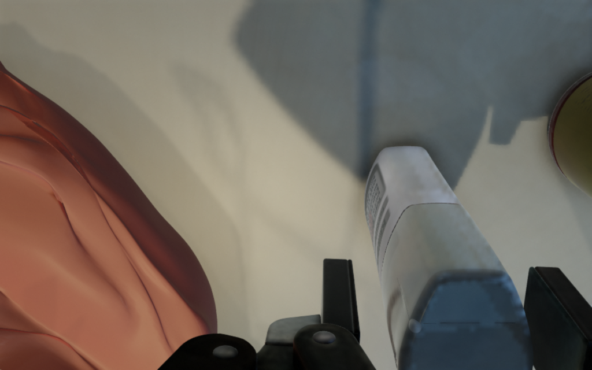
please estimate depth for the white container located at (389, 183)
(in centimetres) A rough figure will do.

Roughly 21 centimetres.

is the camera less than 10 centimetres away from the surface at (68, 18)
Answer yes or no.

No.

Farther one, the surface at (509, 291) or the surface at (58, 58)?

The surface at (58, 58) is farther.

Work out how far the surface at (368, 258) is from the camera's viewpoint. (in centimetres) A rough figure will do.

It's 27 centimetres away.

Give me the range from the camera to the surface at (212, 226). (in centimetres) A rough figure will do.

I'd say 27 centimetres.

